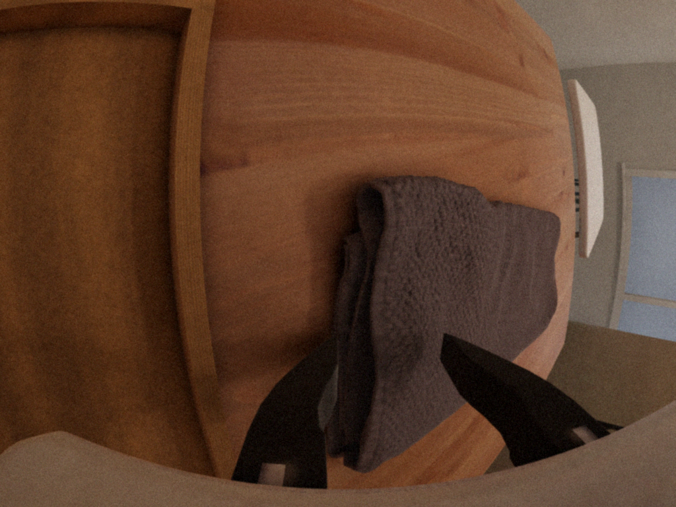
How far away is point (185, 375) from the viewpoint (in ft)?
0.35

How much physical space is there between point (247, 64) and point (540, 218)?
352mm

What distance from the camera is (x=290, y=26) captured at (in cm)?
12.3

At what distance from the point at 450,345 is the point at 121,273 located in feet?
0.46

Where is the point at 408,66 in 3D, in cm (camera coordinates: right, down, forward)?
(4.6, -12.2, 17.5)

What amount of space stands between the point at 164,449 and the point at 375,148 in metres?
0.18

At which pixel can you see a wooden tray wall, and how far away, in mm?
[195,358], 92 mm

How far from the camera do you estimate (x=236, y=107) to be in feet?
0.38

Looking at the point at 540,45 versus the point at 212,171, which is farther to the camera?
the point at 540,45

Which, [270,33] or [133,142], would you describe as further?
[270,33]

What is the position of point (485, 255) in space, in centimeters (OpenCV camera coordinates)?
(9.8, 0.2, 19.2)

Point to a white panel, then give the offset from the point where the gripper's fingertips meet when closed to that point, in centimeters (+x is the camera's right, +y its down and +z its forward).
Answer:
(587, 211), offset (63.2, -15.6, 49.4)

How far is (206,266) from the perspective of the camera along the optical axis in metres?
0.12

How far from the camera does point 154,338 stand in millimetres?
98

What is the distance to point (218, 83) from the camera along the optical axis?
10.8 centimetres

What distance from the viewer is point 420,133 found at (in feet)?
0.61

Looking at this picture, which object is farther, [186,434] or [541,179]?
[541,179]

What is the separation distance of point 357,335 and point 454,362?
5.1cm

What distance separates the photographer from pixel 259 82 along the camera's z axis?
11.9 cm
